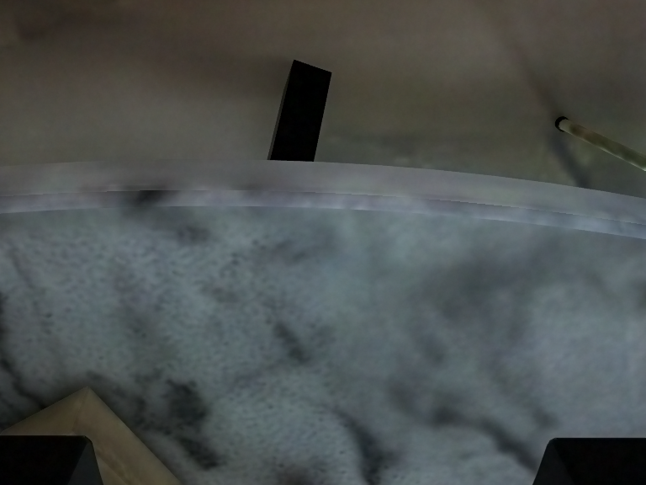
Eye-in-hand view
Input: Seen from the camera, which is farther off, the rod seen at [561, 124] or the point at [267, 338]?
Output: the rod seen at [561, 124]
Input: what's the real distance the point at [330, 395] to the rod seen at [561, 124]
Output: approximately 82.7 cm
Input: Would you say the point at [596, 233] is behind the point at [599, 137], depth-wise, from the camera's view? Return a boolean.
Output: false
